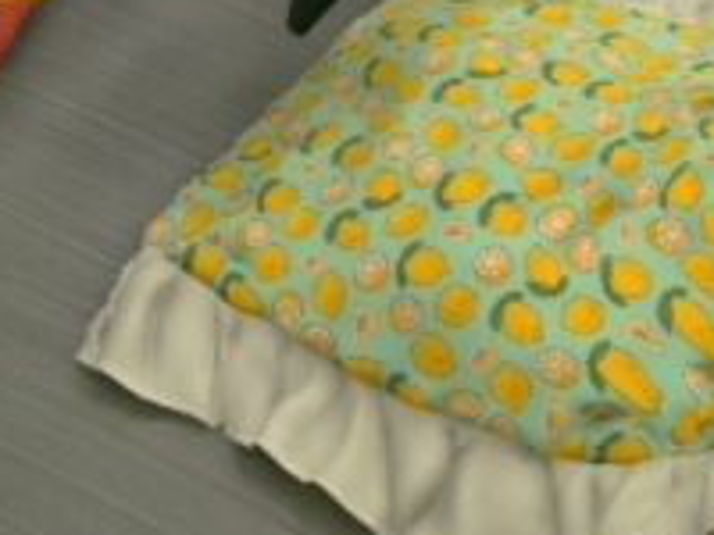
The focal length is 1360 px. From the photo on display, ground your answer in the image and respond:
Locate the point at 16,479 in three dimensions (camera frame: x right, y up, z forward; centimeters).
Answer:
(-17.9, -11.1, 71.0)

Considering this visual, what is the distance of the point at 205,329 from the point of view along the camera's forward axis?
0.75 metres

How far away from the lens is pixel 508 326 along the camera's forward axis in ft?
2.28

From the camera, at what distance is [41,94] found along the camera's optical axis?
87.0 cm

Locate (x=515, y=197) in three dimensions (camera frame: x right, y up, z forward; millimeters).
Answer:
(84, 37, 721)

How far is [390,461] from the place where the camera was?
709 mm

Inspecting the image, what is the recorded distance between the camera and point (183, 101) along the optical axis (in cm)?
87.2

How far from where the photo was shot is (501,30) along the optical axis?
82.0cm

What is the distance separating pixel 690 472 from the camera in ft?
2.17

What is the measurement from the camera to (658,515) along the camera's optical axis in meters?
0.63

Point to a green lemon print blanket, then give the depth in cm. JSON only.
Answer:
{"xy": [551, 222], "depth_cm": 71.9}
